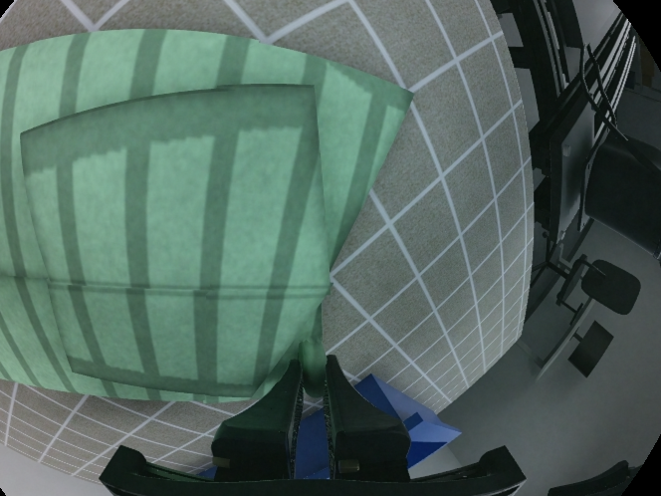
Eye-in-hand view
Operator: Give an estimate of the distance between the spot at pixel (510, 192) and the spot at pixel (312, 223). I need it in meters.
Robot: About 0.157 m apart.
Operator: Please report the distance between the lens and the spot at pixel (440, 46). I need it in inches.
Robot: I'd estimate 3.7 in.
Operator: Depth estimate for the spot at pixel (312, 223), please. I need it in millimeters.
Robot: Maybe 95 mm.
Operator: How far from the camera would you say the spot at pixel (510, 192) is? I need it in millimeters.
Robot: It's 164 mm away.
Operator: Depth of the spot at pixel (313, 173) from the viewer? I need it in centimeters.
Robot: Roughly 8.6 cm.
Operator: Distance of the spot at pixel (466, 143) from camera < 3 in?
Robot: no
